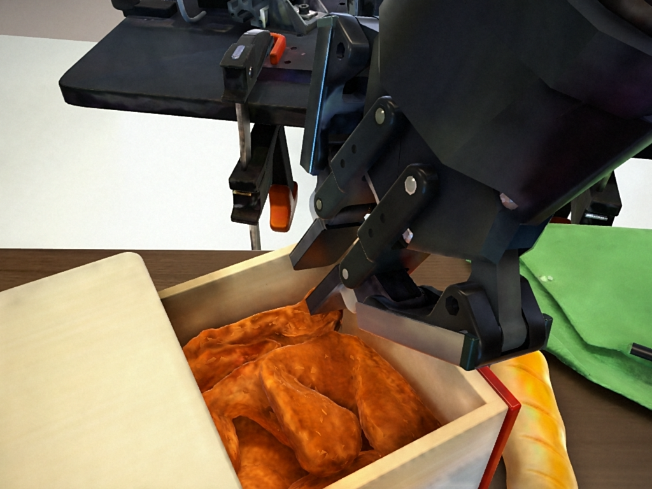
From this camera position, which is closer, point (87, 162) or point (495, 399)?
point (495, 399)

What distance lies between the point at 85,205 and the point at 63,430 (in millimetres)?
1528

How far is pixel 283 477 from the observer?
0.811 feet

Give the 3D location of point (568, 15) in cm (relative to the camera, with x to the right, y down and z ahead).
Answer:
(4.4, -4.1, 10.7)

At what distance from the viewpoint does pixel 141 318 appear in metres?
0.224

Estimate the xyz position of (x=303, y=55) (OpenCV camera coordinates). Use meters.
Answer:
(-0.018, -0.152, 0.478)

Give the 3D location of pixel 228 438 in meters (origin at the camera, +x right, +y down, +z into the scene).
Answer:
(-0.040, 0.080, 0.246)

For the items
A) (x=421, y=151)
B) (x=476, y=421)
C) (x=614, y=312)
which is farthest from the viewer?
(x=614, y=312)

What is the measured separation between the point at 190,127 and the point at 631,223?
1323 millimetres

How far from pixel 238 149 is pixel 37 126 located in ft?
2.211

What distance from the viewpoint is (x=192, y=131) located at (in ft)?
6.190

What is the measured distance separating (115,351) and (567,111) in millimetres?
167

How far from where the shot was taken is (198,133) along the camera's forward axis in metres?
1.878

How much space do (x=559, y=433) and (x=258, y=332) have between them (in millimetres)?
155

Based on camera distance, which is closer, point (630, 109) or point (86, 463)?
point (630, 109)

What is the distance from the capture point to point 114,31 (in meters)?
0.541

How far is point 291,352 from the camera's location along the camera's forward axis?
25.2cm

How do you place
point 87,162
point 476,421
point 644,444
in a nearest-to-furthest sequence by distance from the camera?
1. point 476,421
2. point 644,444
3. point 87,162

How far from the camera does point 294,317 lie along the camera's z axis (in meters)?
0.262

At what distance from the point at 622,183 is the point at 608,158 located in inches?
68.64

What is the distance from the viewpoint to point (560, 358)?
340 millimetres

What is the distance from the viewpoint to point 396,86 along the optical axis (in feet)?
0.461
